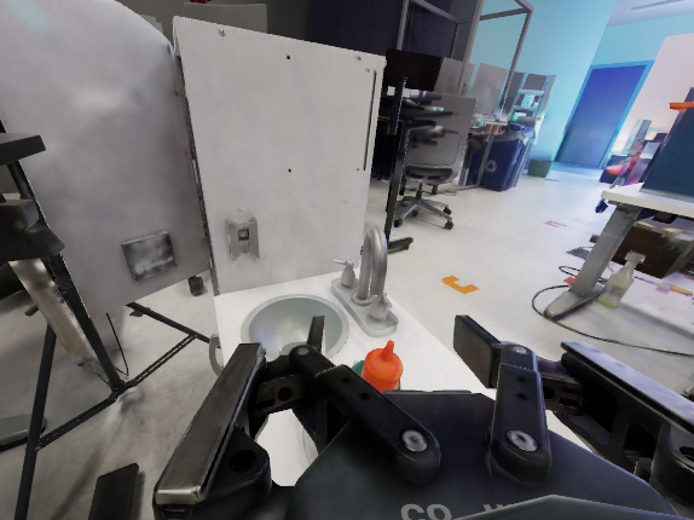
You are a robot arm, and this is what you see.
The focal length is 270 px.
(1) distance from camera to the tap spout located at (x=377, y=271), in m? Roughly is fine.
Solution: 0.35
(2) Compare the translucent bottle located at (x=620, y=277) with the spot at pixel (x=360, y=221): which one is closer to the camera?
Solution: spot at pixel (x=360, y=221)
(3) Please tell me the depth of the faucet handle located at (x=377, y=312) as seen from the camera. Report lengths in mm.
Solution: 419
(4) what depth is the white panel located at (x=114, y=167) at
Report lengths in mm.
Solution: 462
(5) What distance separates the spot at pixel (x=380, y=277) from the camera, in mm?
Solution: 350
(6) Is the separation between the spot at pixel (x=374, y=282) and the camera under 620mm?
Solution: Yes.
